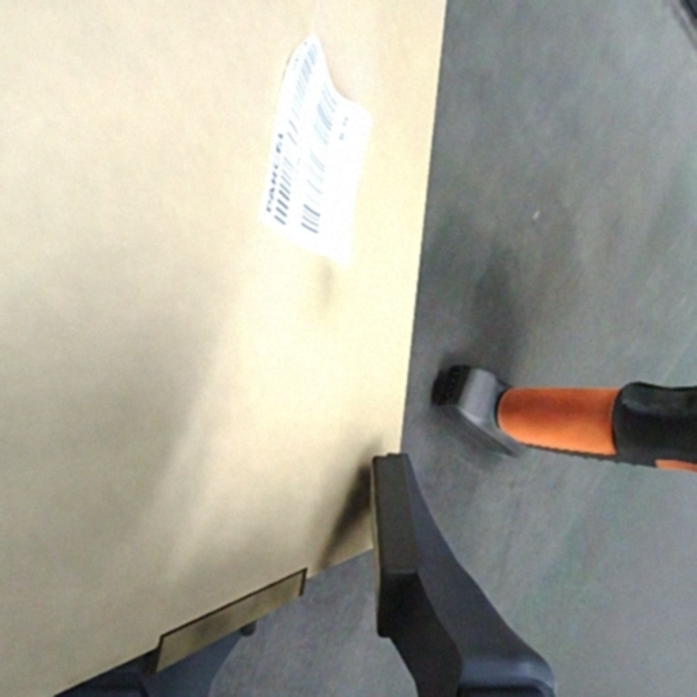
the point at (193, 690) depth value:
4 inches
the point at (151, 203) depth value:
3 inches
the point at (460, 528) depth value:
11 inches
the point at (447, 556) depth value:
4 inches
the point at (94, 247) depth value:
3 inches
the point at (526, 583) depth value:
12 inches
